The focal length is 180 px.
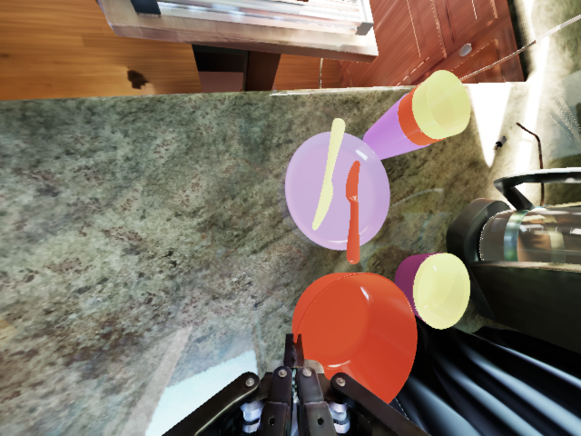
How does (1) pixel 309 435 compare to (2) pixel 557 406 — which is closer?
(1) pixel 309 435

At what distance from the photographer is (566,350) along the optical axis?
32.8 centimetres

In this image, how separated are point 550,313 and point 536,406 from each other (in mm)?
133

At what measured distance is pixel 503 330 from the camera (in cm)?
38.5

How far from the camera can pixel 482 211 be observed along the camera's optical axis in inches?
14.44

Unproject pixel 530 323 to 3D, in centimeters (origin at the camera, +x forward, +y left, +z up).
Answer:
(31.0, -41.6, -18.3)

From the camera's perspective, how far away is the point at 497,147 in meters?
0.430

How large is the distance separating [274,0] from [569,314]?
0.733 m

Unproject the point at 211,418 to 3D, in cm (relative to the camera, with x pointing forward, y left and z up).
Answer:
(8.0, 3.6, -9.0)

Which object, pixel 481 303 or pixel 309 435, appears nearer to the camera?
pixel 309 435

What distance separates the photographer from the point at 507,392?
0.270 m

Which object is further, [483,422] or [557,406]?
[557,406]

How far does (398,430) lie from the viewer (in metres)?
0.076

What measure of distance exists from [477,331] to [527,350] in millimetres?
95

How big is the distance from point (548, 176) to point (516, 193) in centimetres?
4.7

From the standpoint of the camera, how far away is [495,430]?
236 mm

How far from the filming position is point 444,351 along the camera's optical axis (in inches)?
13.22
